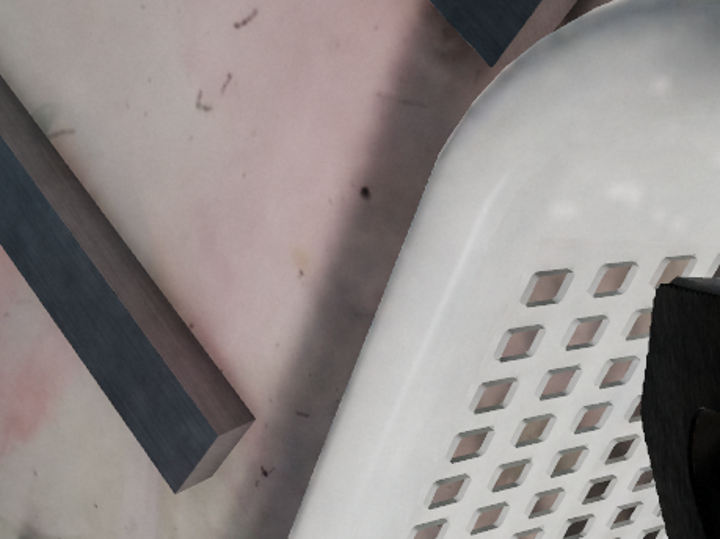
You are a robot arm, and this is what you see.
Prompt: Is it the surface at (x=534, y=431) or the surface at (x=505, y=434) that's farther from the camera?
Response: The surface at (x=534, y=431).

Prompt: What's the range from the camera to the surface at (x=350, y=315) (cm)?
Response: Roughly 32.0cm.

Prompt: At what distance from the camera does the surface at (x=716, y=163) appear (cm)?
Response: Roughly 16.1cm.

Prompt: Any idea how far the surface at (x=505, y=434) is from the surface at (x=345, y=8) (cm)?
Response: Roughly 14.3cm.

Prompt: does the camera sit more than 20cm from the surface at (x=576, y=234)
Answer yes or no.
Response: No.

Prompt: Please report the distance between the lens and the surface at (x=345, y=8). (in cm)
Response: Roughly 29.6cm.

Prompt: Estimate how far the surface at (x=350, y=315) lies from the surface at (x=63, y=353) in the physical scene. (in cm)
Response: Roughly 14.1cm.

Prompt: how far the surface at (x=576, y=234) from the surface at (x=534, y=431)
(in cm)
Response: Roughly 13.4cm.

